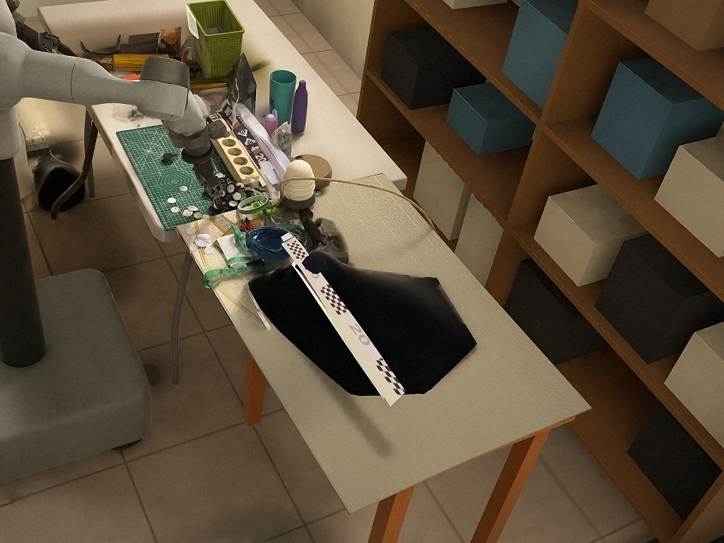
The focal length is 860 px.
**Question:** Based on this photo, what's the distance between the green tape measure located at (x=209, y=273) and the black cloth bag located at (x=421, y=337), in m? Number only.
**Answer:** 0.53

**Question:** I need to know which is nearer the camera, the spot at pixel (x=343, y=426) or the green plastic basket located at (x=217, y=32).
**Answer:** spot at pixel (x=343, y=426)

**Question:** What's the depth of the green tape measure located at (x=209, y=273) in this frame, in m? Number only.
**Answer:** 2.06

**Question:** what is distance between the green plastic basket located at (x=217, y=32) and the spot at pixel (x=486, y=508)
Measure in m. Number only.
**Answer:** 1.66

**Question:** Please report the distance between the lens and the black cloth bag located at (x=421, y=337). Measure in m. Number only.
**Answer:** 1.94

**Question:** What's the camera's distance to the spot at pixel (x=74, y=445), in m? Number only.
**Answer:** 2.42

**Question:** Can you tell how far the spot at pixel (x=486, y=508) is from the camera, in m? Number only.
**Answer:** 2.20

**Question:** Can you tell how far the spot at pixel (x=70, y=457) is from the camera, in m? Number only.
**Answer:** 2.44

